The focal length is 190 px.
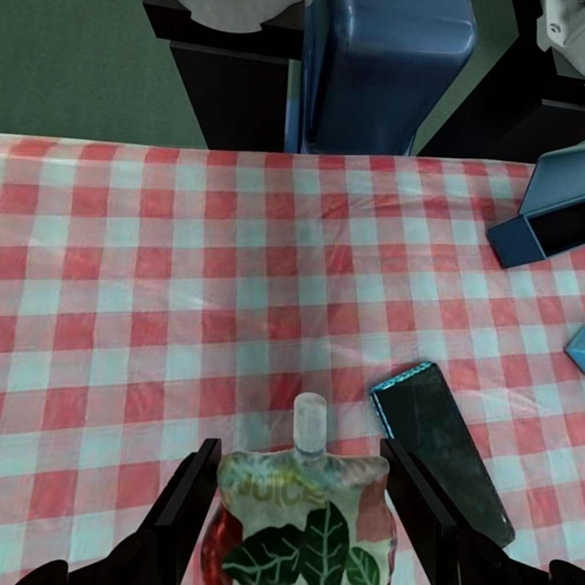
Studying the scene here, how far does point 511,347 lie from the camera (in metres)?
0.200

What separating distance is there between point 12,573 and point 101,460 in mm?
85

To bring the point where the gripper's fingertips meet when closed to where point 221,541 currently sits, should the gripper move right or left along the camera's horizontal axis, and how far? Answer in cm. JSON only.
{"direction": "left", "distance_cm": 3.4}

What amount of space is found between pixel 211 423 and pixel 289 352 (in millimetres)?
90

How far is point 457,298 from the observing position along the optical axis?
20.3 cm

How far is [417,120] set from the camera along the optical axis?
0.329 m

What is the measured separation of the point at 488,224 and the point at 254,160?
0.283 m

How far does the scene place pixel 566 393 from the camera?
198 mm

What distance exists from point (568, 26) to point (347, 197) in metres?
0.390

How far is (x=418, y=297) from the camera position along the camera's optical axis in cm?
19.8

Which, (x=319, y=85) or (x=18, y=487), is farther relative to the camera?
(x=319, y=85)

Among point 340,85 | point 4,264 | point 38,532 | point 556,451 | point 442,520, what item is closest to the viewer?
point 442,520

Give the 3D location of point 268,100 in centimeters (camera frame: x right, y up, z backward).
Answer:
(-3.4, 27.6, -26.8)

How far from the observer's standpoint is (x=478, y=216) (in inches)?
8.72

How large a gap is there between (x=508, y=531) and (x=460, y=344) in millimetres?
158

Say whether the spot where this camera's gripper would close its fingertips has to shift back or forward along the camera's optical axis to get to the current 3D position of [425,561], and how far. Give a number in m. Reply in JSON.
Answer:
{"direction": "back", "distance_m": 0.036}

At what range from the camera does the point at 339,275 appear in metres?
0.193

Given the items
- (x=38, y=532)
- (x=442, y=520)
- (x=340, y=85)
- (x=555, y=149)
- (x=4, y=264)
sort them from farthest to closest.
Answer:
1. (x=555, y=149)
2. (x=340, y=85)
3. (x=4, y=264)
4. (x=38, y=532)
5. (x=442, y=520)

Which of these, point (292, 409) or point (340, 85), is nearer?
point (292, 409)

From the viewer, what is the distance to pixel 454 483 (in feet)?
0.538

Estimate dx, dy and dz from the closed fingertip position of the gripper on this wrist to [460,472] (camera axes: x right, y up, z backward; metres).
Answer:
(0.145, -0.078, -0.068)

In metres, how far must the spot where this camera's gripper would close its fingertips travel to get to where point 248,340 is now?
0.096

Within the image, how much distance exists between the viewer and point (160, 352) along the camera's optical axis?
0.544ft

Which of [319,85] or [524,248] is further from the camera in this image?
[319,85]

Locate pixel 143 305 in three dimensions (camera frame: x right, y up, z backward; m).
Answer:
(-0.136, -0.012, -0.170)

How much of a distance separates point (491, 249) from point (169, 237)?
353 millimetres

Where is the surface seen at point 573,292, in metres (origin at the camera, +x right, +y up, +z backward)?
(0.330, 0.000, -0.218)
